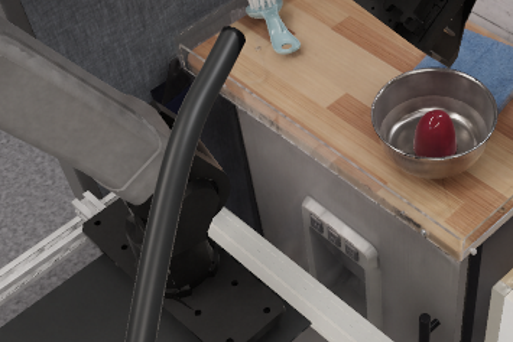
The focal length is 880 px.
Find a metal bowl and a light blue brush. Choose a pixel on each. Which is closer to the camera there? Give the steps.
Metal bowl: at (428, 85), depth ≈ 85.3 cm
Light blue brush: at (269, 9), depth ≈ 94.8 cm
Compare the depths: 85.3 < 94.8
Closer: metal bowl
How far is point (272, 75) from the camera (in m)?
0.914
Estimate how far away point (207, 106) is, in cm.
37.4
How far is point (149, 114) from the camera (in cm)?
62.5
